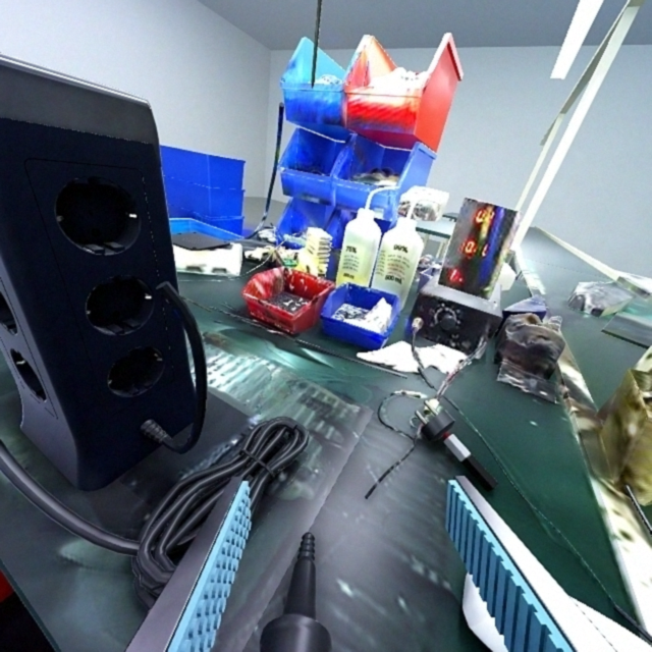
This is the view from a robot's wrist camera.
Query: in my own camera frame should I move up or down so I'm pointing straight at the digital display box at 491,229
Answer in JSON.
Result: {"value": "up"}
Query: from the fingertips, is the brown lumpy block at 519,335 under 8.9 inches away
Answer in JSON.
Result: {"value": false}
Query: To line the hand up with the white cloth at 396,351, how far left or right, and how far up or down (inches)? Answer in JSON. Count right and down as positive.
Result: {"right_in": 3.5, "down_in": -0.2}
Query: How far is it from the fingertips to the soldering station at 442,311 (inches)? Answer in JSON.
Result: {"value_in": 13.7}
